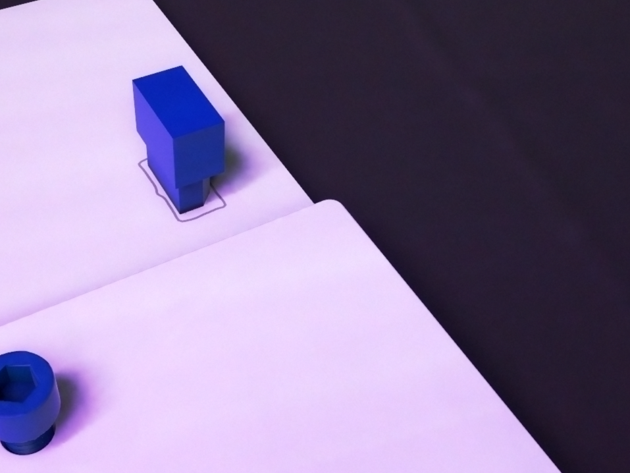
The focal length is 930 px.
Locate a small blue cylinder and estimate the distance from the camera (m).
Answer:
[27,388], 0.150 m

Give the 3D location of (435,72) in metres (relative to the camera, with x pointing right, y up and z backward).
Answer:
(0.034, 0.046, -0.260)

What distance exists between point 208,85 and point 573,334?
0.11 meters

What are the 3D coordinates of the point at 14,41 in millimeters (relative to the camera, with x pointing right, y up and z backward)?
(-79, 51, -245)

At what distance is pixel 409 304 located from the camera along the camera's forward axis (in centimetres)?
18.0

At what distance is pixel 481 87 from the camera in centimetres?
25.7

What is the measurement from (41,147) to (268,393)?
0.09 m

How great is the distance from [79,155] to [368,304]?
83 mm

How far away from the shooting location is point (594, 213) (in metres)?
0.23

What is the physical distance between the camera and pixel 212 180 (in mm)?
217

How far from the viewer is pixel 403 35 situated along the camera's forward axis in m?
0.27

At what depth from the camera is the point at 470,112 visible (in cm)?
25.0

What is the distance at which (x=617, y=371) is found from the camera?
0.647 ft

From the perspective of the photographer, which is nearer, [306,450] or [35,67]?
[306,450]

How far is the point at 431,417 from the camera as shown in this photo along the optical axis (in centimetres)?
16.4

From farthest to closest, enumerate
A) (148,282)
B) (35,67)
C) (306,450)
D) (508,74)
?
(508,74), (35,67), (148,282), (306,450)

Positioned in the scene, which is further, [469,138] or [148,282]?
[469,138]

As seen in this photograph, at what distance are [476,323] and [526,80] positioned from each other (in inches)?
3.48
